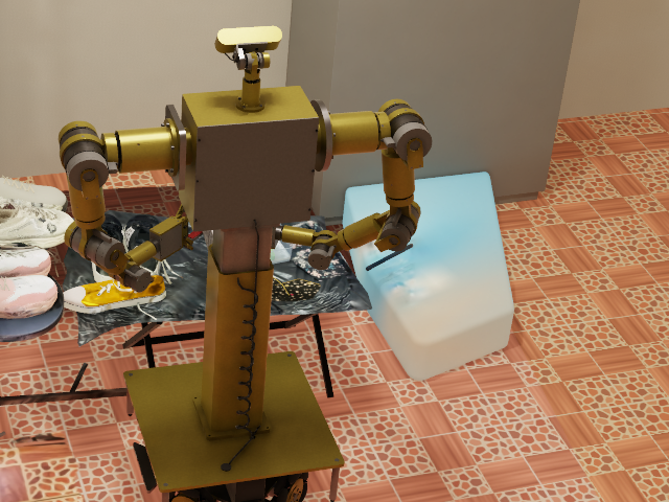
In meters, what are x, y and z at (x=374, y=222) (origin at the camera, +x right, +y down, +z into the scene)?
(0.109, -0.078, 4.255)

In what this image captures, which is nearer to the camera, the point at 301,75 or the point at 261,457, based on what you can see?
the point at 261,457

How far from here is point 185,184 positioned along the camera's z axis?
3.853m

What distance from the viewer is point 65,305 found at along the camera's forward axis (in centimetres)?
441.7

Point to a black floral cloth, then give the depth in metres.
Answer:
(295,291), 4.597 metres

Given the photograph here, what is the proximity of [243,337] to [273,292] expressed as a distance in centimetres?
58.6

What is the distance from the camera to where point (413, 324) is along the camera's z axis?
16.153 ft

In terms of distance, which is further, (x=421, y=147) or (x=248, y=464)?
(x=248, y=464)

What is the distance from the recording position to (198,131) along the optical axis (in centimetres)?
366.6

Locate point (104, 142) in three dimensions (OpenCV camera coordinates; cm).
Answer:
(-54.0, -25.3, 369.6)

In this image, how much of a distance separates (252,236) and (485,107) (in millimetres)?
1898

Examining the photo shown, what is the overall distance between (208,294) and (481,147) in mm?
1877

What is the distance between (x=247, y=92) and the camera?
372.6 cm

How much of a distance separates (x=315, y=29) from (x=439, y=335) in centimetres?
120.2

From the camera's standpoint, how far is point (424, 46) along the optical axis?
5.357 m

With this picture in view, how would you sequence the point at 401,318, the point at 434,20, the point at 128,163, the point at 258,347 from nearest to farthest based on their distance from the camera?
the point at 128,163 → the point at 258,347 → the point at 401,318 → the point at 434,20

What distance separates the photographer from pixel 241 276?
12.973 feet

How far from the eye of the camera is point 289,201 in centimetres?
385.4
